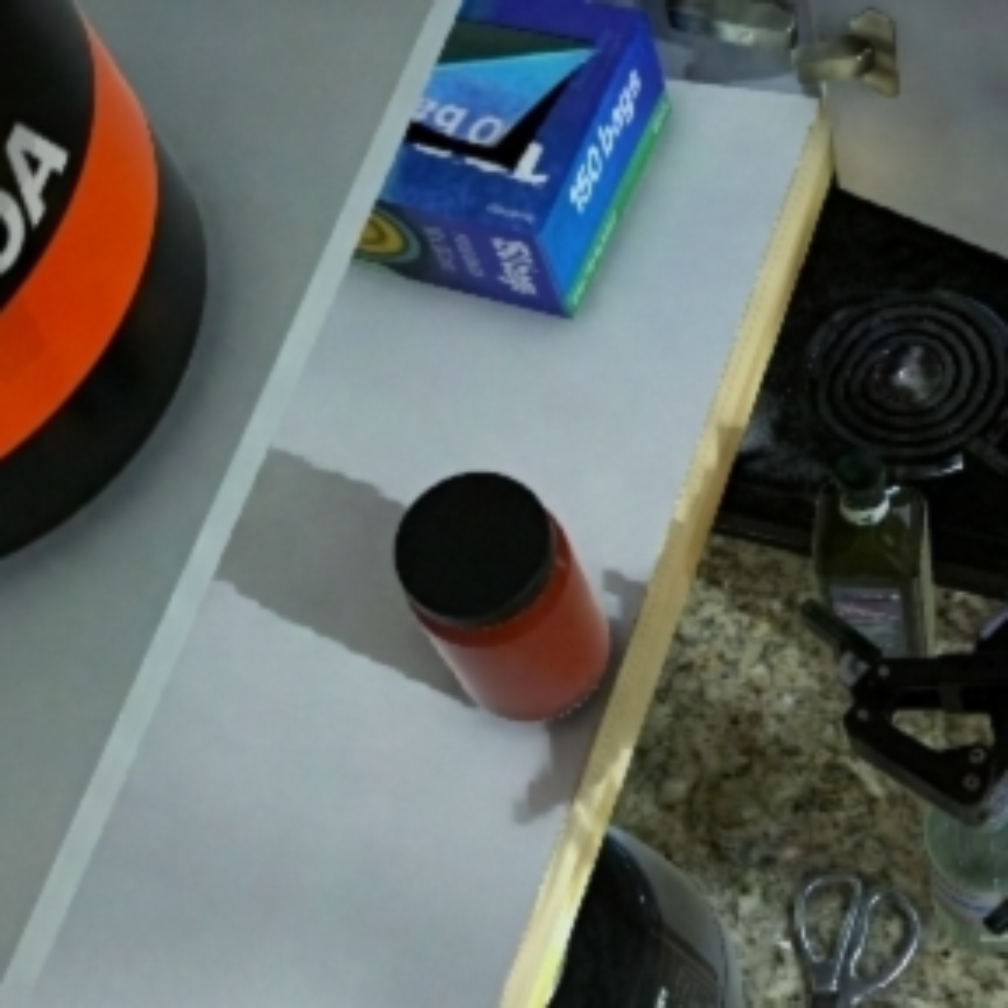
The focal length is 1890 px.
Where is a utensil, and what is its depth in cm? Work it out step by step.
Position in the image: (831, 978)
Endpoints: (846, 871), (872, 993)
Apparent size = sqrt((872 - 846)^2 + (993 - 871)^2) = 125 px
True size: about 9.0 cm
Depth = focal length * true size / apparent size = 1890 * 9.0 / 125 = 136.1 cm
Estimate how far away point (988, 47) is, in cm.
82.4
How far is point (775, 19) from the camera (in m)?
0.894
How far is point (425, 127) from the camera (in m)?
0.929
